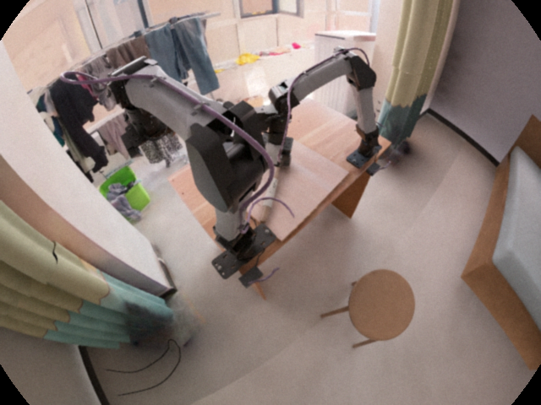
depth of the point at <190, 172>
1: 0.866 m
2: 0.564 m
1: 0.866 m
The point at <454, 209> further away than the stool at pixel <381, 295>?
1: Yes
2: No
1: Yes
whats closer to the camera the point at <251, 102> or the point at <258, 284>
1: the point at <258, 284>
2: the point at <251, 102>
1: the point at <258, 284>
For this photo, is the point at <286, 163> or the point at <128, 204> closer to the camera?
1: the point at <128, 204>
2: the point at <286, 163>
2: the point at <286, 163>
